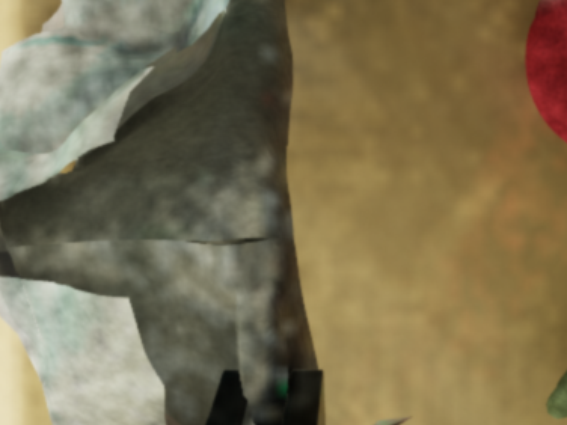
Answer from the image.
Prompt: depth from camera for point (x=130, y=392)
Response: Estimated at 11.2 centimeters.

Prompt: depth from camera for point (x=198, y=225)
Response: Estimated at 12.8 centimeters.

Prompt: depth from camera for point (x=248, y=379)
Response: Estimated at 11.6 centimeters.

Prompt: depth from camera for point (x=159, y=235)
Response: Estimated at 13.3 centimeters.

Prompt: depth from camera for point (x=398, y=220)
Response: Estimated at 25.1 centimeters.

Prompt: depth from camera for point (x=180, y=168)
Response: Estimated at 13.9 centimeters.

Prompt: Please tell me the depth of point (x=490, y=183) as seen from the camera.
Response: 24.1 centimeters or so.

